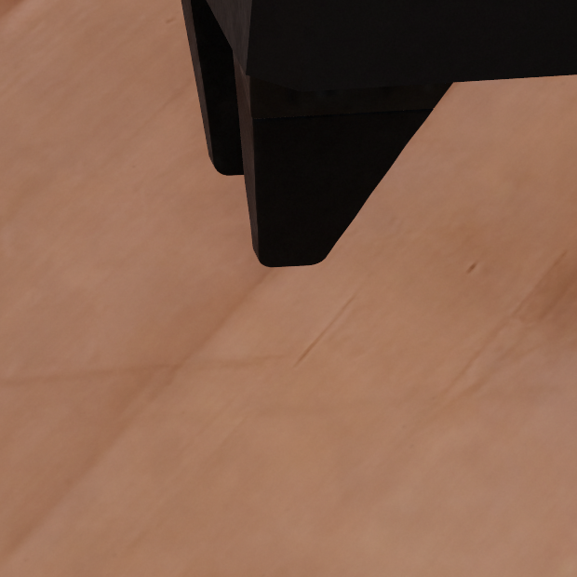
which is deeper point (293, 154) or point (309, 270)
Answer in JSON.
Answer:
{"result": "point (309, 270)"}
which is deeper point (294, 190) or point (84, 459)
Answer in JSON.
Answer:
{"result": "point (84, 459)"}
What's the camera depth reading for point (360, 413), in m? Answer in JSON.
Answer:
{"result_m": 0.540}
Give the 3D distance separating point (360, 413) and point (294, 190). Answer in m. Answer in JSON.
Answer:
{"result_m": 0.125}
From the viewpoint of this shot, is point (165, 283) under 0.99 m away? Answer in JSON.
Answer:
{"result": true}
